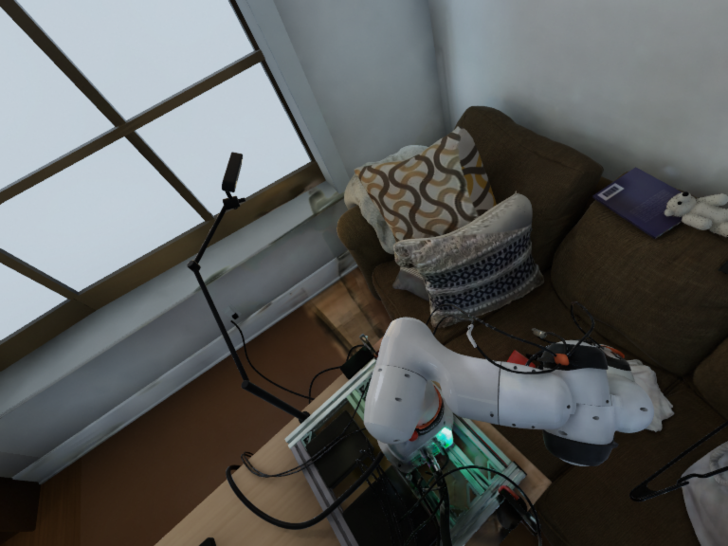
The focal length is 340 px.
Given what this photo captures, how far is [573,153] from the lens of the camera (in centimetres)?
121.4

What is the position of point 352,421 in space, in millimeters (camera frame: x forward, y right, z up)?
(1021, -35, -444)

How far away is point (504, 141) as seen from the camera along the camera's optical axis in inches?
54.17

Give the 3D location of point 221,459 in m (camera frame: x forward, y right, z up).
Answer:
(1.884, -0.788, -1.028)

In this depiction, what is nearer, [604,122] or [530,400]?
[530,400]

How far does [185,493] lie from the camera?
6.023ft

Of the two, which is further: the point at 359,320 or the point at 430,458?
the point at 359,320

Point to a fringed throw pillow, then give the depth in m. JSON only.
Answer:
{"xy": [477, 282], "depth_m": 1.235}

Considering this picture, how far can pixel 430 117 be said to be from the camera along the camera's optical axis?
196.9 cm

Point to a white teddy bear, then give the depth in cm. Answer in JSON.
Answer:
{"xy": [705, 216], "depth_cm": 92.9}

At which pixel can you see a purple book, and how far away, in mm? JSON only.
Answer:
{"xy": [638, 190], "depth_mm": 1081}

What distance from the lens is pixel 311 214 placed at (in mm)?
1931

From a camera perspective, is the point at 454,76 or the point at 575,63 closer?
the point at 575,63

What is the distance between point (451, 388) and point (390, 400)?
11.4cm

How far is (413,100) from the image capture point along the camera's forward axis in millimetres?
1846

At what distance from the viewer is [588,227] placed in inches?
45.66

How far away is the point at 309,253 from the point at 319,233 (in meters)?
0.149

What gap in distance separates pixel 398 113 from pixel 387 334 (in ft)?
4.947

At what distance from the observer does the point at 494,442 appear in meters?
0.912

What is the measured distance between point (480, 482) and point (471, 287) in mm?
628
